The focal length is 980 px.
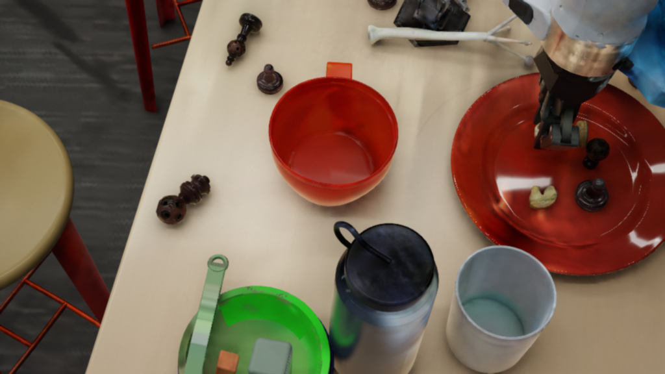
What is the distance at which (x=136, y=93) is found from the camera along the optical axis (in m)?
2.315

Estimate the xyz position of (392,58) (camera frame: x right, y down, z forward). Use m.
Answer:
(0.072, -0.154, 1.171)

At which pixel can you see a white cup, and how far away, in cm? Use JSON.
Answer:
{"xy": [510, 293], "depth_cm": 99.4}

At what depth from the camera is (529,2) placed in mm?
911

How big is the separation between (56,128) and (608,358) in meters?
1.594

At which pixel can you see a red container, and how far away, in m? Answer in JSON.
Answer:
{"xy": [341, 126], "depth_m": 1.116}

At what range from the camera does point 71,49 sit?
2370 millimetres

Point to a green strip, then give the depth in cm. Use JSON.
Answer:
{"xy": [206, 324], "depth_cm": 93.0}

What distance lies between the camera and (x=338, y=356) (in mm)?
941

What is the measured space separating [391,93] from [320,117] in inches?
3.85

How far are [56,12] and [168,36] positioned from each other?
289 mm

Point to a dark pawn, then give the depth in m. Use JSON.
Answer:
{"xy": [595, 197], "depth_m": 1.066}

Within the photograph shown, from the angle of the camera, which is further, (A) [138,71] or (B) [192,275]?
(A) [138,71]

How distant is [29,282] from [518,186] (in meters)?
1.119

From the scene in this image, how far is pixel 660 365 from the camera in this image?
3.273 feet

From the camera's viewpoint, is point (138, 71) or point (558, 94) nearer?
point (558, 94)

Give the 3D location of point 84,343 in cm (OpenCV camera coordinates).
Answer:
(-51.3, 32.4, 201.8)

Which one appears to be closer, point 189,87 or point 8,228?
point 189,87

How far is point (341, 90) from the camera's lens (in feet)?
3.527

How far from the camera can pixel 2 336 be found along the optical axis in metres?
2.021

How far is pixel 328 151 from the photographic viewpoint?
1.105 m
